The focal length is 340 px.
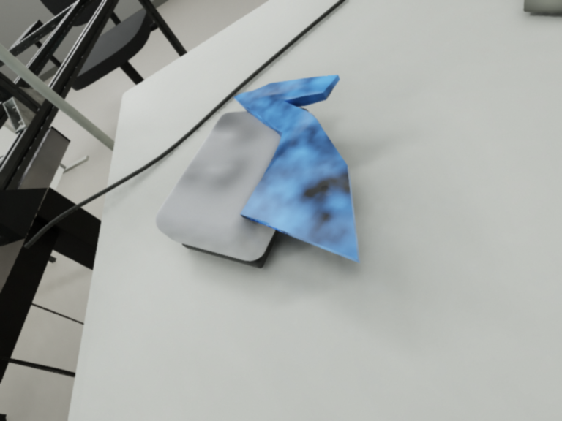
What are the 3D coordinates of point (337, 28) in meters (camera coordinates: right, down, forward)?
(0.048, -0.153, 0.290)

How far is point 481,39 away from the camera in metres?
0.206

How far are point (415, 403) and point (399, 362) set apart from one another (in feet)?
0.046

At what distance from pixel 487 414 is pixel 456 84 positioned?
164 millimetres

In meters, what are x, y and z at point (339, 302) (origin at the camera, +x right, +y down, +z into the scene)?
(0.026, 0.041, 0.153)

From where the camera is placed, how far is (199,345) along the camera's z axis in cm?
17.3

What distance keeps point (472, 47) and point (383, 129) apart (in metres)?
0.075

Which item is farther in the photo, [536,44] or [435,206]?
[536,44]

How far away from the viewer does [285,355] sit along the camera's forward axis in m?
0.150

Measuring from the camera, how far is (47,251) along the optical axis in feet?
1.445

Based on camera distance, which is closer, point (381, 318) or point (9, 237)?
point (381, 318)

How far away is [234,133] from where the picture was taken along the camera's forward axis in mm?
204

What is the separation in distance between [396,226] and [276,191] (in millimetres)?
59

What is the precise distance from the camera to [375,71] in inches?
9.22

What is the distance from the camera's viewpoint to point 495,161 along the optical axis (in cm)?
15.8

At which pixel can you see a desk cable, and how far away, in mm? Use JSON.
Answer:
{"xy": [127, 178], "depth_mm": 292}

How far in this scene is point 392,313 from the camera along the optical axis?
0.140 metres

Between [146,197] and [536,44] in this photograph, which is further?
[146,197]
